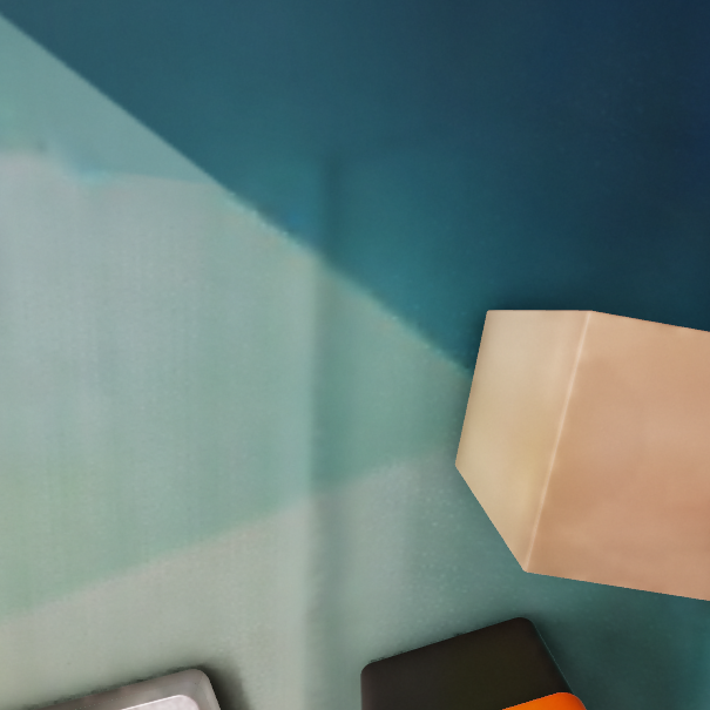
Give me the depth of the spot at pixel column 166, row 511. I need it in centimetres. 15.0 centimeters
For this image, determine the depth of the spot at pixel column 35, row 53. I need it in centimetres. 13.2 centimeters
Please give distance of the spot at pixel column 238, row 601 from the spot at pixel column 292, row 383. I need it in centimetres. 9.4 centimeters
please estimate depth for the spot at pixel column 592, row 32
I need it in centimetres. 13.1 centimeters
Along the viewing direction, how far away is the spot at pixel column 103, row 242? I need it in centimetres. 13.9 centimeters
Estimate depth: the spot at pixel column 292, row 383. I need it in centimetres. 14.4 centimeters
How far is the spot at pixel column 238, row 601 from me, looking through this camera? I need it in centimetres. 15.5 centimeters
